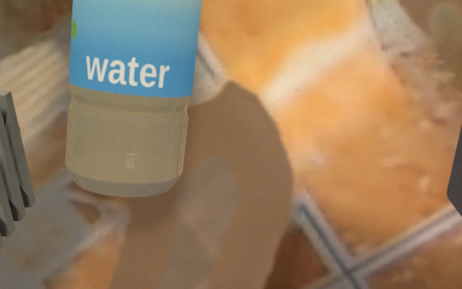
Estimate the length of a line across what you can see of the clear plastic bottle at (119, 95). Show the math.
True size ~ 5.4 cm
Endpoints: (70, 93), (190, 100)
Size in the image = sqrt((190 - 70)**2 + (100 - 93)**2) = 120 px
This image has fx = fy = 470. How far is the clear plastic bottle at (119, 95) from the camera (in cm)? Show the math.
Depth = focal length * true size / size in the image = 470 * 5.4 / 120 = 21.1 cm
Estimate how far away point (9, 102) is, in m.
0.072
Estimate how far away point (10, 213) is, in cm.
7.2
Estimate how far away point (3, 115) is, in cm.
7.1
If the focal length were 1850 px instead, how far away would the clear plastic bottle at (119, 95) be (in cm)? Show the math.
Depth = focal length * true size / size in the image = 1850 * 5.4 / 120 = 83.2 cm
